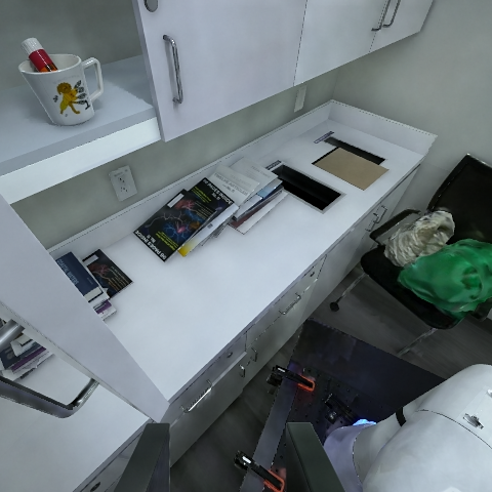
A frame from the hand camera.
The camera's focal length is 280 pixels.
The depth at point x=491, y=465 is 26.1 cm.
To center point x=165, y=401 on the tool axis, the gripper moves 5.9 cm to the left and 7.2 cm down.
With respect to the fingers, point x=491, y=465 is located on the right.
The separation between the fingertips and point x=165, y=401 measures 19.7 cm.
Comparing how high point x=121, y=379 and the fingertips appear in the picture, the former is higher.
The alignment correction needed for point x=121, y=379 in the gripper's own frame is 6.4 cm to the left and 1.3 cm down.
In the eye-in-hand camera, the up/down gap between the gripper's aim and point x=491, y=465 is 13.8 cm down.
